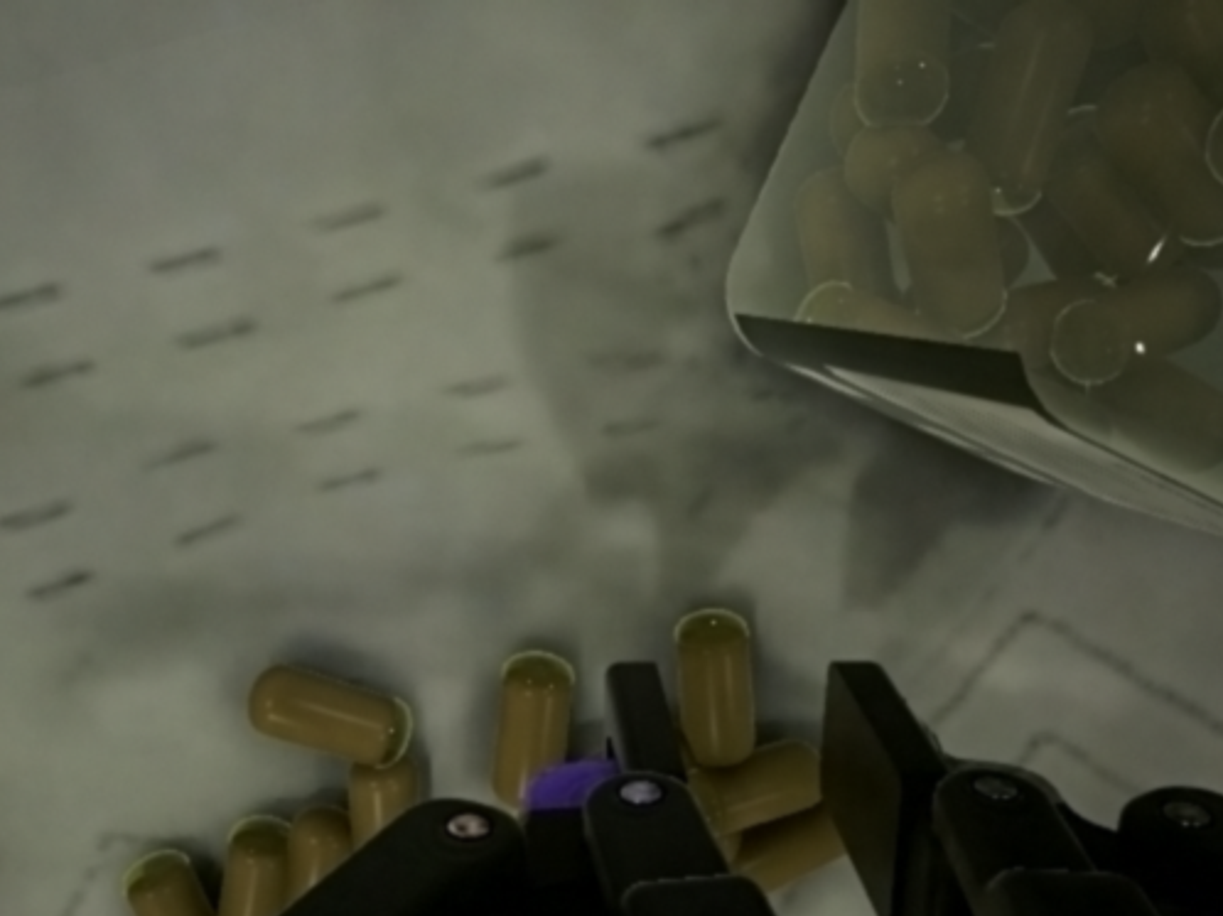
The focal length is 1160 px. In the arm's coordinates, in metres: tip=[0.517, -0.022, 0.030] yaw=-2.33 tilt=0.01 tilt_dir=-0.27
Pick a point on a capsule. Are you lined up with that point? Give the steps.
Capsule: at (706, 647)
Going straight down, the gripper lands at: (711, 668)
Gap right in the picture ≈ -0.001 m
Gap up in the picture ≈ 0.003 m
Picture right, in the arm's axes = (cos(yaw), sin(yaw)) = (cos(-2.33), sin(-2.33)) = (-0.688, -0.725)
Picture up, in the arm's axes = (-sin(yaw), cos(yaw)) = (0.725, -0.688)
Move = gap right × picture right + gap up × picture up = -0.001 × (-0.688, -0.725) + 0.003 × (0.725, -0.688) = (0.003, -0.001) m
Goal = tip + move = (0.517, -0.022) + (0.003, -0.001) = (0.520, -0.023) m
Distance to move = √(0.003² + (-0.001)²) = 0.003 m
Lined up (within 0.02 m)? 0.003 < 0.02, so yes
